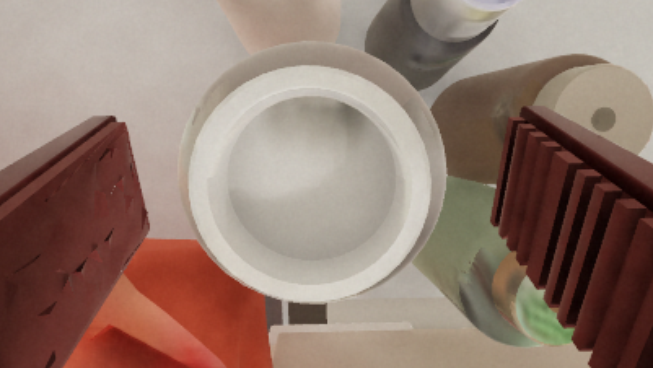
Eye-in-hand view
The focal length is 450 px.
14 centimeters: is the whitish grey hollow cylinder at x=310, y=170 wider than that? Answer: nope
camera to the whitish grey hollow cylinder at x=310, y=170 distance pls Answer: 9.5 centimeters
